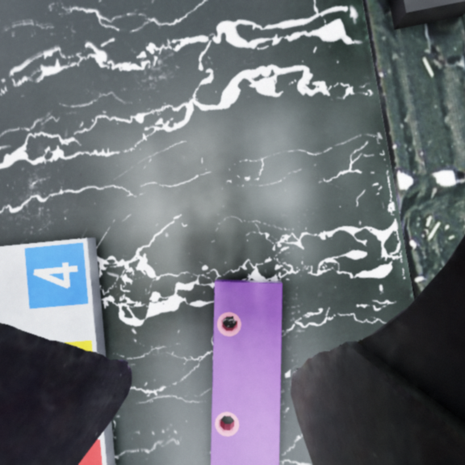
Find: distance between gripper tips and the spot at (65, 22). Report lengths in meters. 0.26
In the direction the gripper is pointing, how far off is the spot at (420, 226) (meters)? 0.06
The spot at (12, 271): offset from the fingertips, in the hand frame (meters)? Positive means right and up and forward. -0.15, 0.02, 0.06
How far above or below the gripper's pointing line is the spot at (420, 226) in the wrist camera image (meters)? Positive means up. 0.06
